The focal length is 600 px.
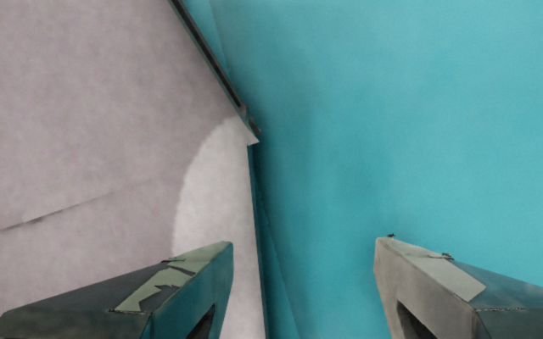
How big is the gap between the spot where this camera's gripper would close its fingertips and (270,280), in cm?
3.6

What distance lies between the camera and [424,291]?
0.404 feet

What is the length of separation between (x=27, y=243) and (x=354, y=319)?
0.348 ft

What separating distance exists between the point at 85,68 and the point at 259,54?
2.21 inches

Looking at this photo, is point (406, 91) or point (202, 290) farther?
point (406, 91)

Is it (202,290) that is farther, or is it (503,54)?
(503,54)

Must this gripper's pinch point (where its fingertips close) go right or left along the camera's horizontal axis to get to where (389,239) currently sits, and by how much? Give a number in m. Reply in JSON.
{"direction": "right", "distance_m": 0.023}

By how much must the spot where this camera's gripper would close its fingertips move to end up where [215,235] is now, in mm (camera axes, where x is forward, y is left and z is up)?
(20, 26, 3)

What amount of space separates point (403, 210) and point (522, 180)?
0.041m

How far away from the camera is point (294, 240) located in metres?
0.199

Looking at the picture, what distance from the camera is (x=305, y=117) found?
0.201 meters

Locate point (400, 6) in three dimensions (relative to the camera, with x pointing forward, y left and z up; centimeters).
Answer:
(20.3, -4.3, 5.5)

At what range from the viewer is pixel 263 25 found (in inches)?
7.95

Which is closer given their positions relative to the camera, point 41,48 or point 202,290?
point 202,290

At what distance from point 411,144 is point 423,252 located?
0.206ft

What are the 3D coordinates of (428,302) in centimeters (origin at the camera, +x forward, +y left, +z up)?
(12.1, -3.1, -2.7)

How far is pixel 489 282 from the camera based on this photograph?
0.378ft

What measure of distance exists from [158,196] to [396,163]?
0.258 feet

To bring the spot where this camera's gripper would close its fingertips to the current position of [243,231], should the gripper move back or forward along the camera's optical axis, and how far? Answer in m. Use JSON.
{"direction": "forward", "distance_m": 0.020}

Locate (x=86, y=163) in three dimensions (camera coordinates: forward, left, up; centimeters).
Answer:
(18.2, 5.6, 0.2)

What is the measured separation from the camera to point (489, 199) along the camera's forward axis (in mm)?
200

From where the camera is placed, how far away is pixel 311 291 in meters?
0.199

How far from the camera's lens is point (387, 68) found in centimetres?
20.2

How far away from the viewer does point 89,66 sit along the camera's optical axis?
0.183 meters

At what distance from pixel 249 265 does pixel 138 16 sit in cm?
8.4
